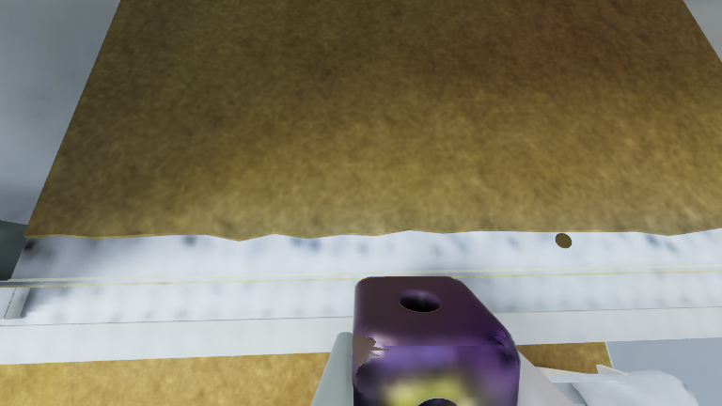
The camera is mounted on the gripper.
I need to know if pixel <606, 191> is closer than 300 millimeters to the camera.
yep
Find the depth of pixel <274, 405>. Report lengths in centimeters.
about 31.7 centimeters
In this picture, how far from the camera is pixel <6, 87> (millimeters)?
about 135 millimeters
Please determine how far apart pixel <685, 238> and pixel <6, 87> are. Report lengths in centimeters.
about 39.8 centimeters
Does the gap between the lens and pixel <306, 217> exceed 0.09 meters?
yep
